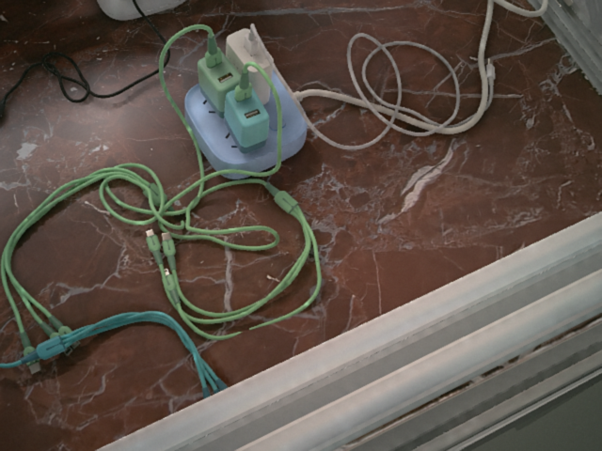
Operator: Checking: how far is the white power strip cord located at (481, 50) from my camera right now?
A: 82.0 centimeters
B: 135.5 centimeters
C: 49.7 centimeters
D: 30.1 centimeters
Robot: A
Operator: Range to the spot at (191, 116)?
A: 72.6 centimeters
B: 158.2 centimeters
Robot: A
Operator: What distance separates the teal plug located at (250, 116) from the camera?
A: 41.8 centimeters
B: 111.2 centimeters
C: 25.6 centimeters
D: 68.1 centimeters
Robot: D
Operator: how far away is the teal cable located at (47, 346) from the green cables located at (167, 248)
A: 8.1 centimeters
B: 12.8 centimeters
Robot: B
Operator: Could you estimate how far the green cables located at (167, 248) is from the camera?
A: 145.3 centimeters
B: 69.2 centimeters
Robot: B
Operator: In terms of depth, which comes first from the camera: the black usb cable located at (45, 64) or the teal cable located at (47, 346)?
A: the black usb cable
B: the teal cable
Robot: B
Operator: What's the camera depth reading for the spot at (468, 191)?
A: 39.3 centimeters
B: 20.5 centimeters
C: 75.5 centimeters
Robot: C
